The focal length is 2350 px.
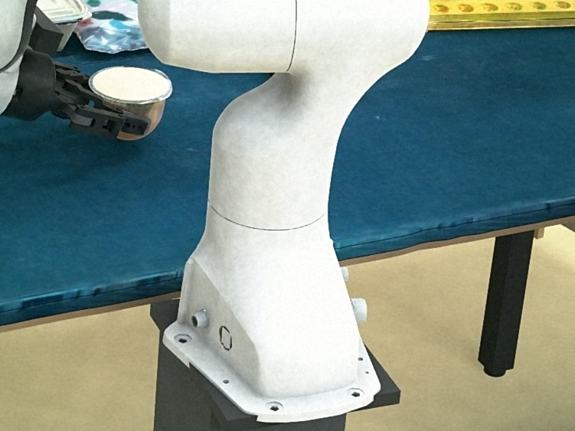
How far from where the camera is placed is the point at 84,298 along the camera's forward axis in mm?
2287

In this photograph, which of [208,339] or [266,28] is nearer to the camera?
[266,28]

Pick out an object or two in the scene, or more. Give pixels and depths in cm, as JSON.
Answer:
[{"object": "cup", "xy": [125, 86], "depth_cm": 249.9}]

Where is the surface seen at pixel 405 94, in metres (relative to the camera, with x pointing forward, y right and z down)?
(2.699, 0.135, -0.139)

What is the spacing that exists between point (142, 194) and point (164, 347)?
0.23 metres

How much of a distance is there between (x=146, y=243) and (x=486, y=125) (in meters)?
0.48

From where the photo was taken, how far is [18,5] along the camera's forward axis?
2.25 m

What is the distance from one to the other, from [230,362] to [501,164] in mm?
545

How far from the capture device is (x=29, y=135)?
99.98 inches

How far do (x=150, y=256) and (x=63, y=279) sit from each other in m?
0.10

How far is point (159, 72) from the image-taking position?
2.54 m

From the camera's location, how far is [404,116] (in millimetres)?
2650

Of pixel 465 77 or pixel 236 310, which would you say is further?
pixel 465 77

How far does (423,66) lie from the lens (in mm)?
2767

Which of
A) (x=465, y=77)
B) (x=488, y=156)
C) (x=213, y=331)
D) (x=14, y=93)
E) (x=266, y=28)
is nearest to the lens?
(x=266, y=28)

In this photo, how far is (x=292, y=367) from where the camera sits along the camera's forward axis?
2.10 m

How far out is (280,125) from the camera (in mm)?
2076

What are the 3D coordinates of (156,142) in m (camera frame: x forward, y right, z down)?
(2.549, -0.142, -0.079)
